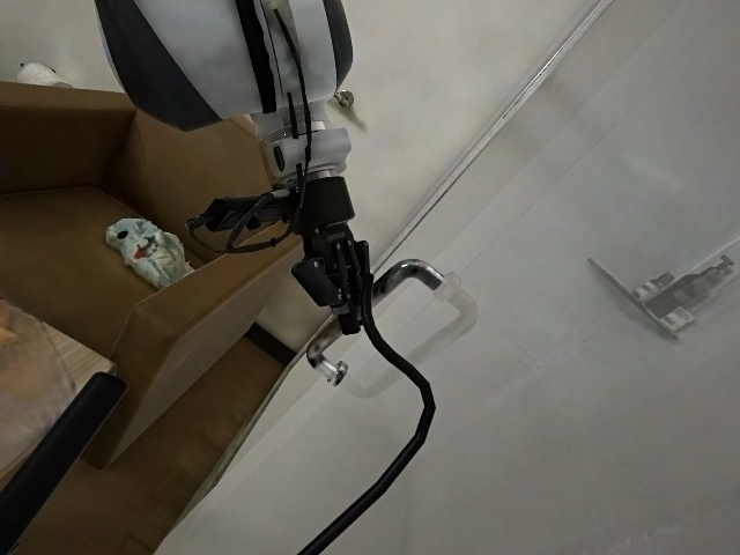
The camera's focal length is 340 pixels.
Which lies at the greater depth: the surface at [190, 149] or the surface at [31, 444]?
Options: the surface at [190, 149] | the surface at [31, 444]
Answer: the surface at [190, 149]
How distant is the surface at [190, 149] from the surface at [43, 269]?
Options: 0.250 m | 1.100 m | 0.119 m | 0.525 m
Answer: 0.525 m
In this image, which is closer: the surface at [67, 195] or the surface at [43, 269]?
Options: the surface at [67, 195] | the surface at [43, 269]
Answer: the surface at [43, 269]
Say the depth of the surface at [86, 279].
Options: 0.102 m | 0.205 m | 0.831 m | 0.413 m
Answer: 0.831 m
